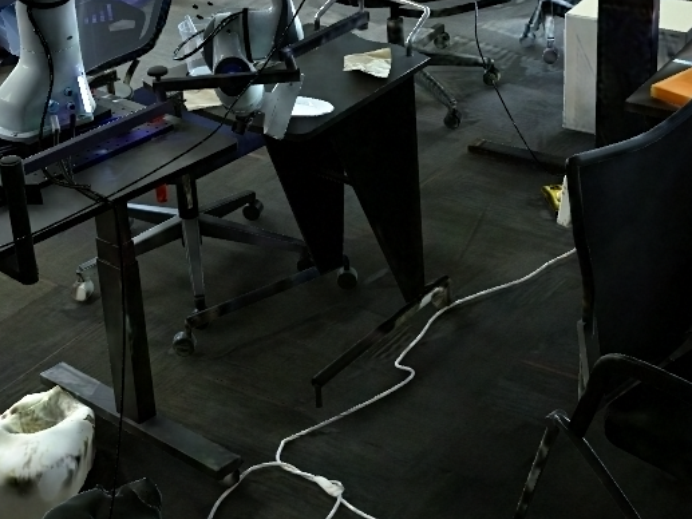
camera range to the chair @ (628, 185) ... 2.74 meters
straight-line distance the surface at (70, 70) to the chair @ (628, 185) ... 1.07 meters
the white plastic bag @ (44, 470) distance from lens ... 3.29 meters
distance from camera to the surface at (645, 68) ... 4.40 meters
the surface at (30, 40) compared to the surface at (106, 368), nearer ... the surface at (30, 40)
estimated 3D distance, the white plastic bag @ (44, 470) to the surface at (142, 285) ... 1.00 meters
